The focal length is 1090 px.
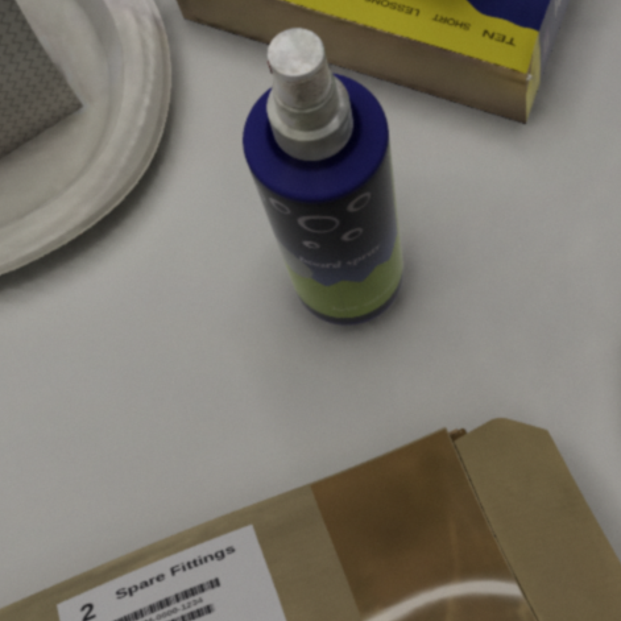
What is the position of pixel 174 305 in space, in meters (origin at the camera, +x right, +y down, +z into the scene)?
(-0.062, -0.003, 0.507)

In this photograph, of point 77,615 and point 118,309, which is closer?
point 77,615

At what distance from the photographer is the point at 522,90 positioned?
1.608ft

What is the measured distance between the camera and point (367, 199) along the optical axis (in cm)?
38.1

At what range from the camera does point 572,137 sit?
0.513 m

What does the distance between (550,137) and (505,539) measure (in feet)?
0.690

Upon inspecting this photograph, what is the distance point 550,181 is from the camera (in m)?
0.507

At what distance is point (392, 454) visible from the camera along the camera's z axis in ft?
1.391

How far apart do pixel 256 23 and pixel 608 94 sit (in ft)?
0.583

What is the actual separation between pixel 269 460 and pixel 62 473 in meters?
0.090

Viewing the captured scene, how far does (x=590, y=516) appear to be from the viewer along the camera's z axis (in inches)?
15.92

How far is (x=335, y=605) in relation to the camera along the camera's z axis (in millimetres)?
392

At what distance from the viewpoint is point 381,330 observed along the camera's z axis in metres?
0.492

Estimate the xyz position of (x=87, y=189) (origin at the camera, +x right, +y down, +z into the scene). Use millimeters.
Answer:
(-103, -57, 508)

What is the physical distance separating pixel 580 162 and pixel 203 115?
0.187 m
